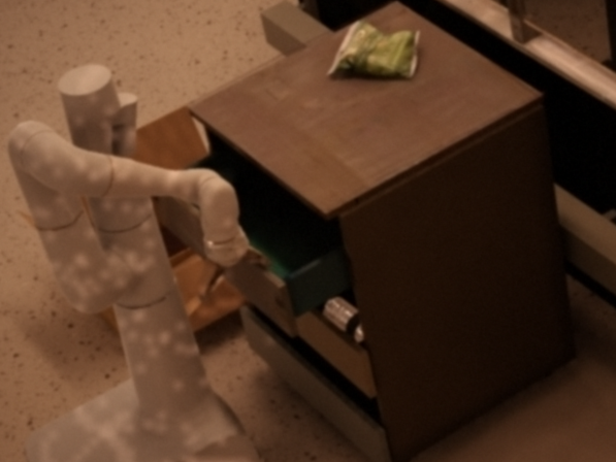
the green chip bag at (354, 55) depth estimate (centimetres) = 480
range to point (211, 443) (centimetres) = 475
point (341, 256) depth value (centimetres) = 452
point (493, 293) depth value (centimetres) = 481
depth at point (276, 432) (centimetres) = 516
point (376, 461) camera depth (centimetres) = 489
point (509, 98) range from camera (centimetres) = 463
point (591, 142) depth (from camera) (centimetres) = 489
